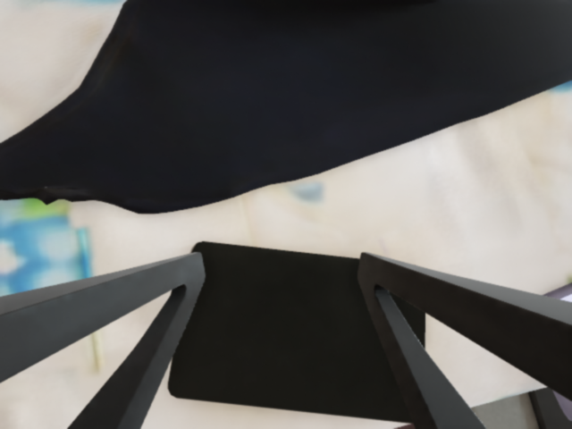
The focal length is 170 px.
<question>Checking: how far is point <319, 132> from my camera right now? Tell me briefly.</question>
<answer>Point <319, 132> has a depth from the camera of 11.2 centimeters.</answer>
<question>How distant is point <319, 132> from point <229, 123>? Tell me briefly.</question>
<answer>The segment joining point <229, 123> and point <319, 132> has a length of 5.9 centimeters.</answer>
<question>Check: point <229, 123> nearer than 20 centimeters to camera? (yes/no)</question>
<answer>yes</answer>
